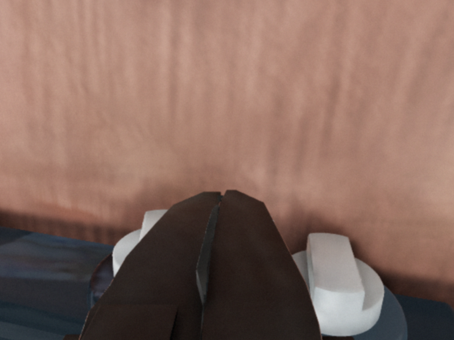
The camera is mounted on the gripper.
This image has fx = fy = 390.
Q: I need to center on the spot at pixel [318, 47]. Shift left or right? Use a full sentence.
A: Horizontally, the spot at pixel [318, 47] is offset from the gripper to the right.
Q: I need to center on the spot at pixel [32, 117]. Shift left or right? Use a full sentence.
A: Horizontally, the spot at pixel [32, 117] is offset from the gripper to the left.
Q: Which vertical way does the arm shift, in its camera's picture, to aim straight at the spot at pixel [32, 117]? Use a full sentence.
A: The gripper, to aim squarely at the spot at pixel [32, 117], must move in the image up.
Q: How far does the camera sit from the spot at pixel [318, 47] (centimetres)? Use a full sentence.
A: From the viewpoint of this photo, the spot at pixel [318, 47] is 10.2cm away.
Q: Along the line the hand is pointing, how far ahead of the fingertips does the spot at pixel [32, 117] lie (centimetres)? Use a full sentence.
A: Along the tool axis, the spot at pixel [32, 117] sits beyond the tool tip by 4.7cm.
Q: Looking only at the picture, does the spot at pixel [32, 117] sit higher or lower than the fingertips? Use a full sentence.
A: The spot at pixel [32, 117] is higher in the picture.
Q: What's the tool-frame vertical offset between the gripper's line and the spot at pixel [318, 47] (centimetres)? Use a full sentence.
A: Measured in the wrist cam image, the spot at pixel [318, 47]'s vertical distance from the end effector's aim line is 4.2cm up.
